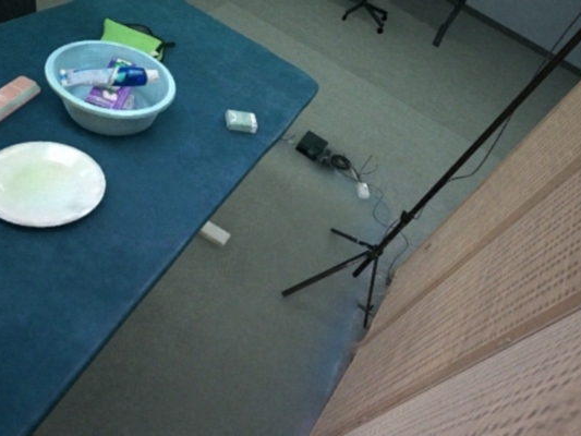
Need depth of the pink long case located at (14, 94) from the camera. No need to be exact.
Answer:
About 32 inches.
what's the real distance the white round plate located at (52, 191) to the point at (397, 340)
No need to be exact.
Answer:
About 39 inches.
Identify whichever of the point at (546, 266) and the thin black pole located at (521, 97) lies farther from the camera.
Answer:
The thin black pole located at (521, 97).
